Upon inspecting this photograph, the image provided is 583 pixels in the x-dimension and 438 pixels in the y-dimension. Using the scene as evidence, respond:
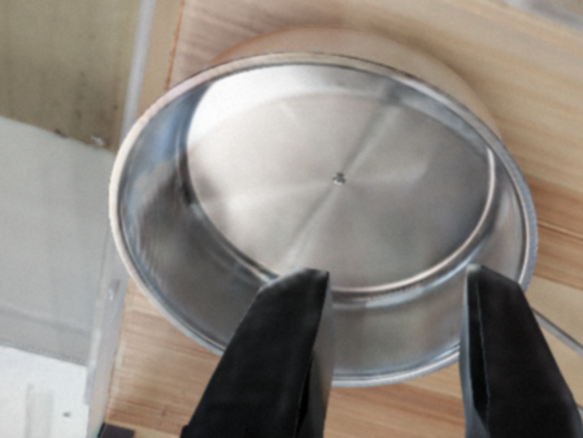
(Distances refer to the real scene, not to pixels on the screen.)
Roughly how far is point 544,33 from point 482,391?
0.290ft

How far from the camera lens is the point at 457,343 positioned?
0.626 feet

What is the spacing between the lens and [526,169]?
0.186 metres

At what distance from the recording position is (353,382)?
203mm

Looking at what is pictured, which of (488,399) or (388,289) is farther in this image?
(388,289)

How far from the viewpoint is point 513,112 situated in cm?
17.7

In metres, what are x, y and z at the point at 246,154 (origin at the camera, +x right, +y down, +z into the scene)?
(-0.011, -0.016, 0.197)

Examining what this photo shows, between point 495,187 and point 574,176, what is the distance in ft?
0.067

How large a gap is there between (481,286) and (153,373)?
6.10 inches

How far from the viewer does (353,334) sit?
0.699 ft

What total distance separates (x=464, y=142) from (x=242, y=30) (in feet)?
0.192

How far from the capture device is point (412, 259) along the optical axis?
0.210 meters

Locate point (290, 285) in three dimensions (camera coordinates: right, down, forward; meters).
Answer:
(0.000, 0.012, 0.142)

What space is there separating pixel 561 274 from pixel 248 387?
0.388ft

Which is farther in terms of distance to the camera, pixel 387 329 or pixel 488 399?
pixel 387 329

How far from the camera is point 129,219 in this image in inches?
7.18

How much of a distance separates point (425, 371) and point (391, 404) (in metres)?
0.061

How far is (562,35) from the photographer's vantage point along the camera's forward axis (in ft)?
0.535

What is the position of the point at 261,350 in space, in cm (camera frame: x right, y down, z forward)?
(-0.5, 2.2, 12.8)

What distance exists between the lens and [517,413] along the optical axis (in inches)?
4.25
